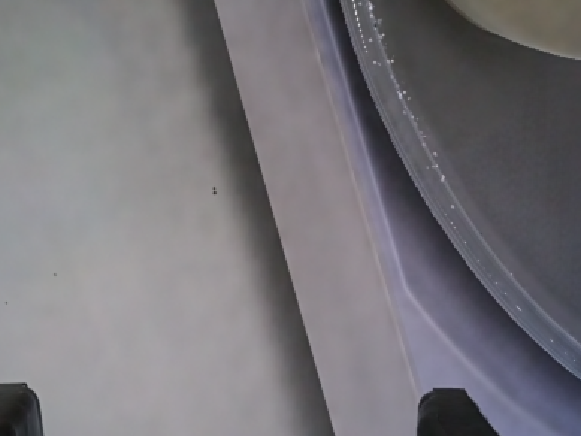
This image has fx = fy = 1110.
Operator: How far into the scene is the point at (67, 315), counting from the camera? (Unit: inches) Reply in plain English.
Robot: I'd say 10.4 inches.
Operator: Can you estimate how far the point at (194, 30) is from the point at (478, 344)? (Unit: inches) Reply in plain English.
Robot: Roughly 4.7 inches in a straight line.
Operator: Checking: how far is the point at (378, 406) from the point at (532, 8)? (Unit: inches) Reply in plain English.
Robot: Best guess: 4.0 inches.
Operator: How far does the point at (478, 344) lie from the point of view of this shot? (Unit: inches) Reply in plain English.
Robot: I'd say 11.0 inches.
